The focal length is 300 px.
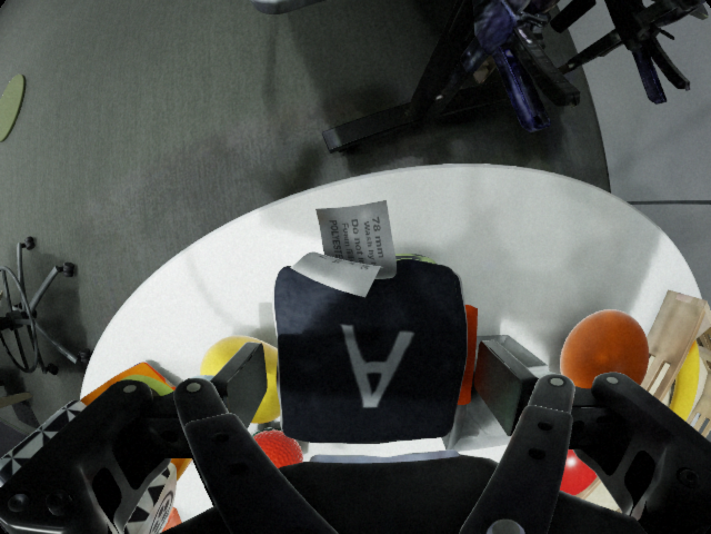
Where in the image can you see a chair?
[24, 312]

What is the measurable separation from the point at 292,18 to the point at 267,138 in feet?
1.59

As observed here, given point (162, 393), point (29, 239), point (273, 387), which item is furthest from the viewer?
point (29, 239)

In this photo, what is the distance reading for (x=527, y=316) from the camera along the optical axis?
0.627 feet

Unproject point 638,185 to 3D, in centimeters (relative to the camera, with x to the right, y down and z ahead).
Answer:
(101.2, -29.2, 72.1)

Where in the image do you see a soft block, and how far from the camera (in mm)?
(417, 338), 108 mm

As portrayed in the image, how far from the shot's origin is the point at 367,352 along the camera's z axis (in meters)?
0.11

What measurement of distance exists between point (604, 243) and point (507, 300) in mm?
103

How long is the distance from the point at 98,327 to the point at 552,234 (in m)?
1.51

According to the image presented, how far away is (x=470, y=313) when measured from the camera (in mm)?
113

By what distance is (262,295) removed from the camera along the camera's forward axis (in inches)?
7.43

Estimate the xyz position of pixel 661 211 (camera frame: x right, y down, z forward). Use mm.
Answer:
(1026, -184, 632)

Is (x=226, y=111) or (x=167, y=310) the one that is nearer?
(x=167, y=310)

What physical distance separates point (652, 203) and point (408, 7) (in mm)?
1107

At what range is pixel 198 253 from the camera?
0.18 meters

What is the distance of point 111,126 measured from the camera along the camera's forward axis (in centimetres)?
85.0

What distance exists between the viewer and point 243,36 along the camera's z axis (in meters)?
0.82

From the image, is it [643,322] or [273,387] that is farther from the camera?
[643,322]

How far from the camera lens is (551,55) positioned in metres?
0.81
